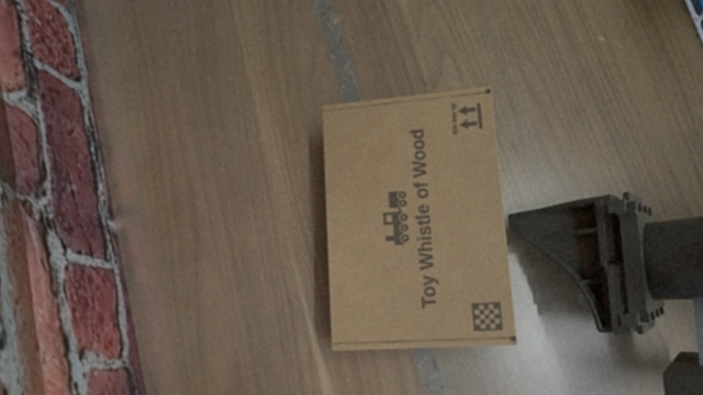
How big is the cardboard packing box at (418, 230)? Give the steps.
True size ≈ 20.9 cm
Opposite edges: (412, 95), (424, 347)
Size in the image = √((424 - 412)² + (347 - 95)²) = 252 px
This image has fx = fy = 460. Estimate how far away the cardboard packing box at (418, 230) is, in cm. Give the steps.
Depth = focal length × true size / size in the image = 460 × 20.9 / 252 = 38.2 cm
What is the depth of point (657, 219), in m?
0.409
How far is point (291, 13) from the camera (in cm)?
48.7
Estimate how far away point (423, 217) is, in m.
0.371
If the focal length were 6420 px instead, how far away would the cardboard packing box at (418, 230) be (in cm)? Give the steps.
Depth = focal length × true size / size in the image = 6420 × 20.9 / 252 = 532.5 cm
